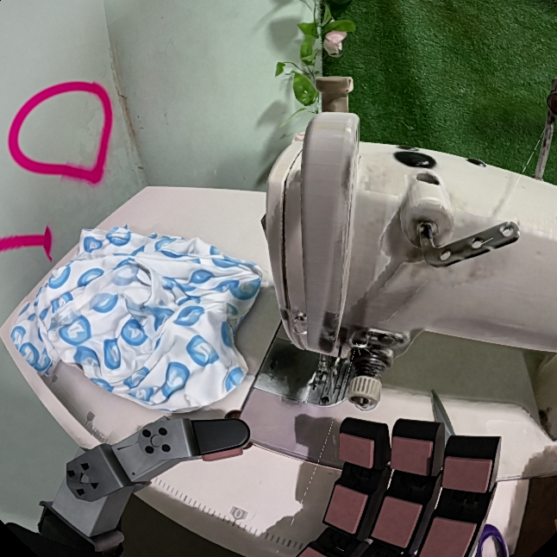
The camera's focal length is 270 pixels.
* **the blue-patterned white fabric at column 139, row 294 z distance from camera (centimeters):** 30.6
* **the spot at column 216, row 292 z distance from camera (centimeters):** 34.0
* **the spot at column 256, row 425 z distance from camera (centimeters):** 22.7
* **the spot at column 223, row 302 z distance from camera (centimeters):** 31.9
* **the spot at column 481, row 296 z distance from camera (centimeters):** 8.3
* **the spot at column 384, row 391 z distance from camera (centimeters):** 23.4
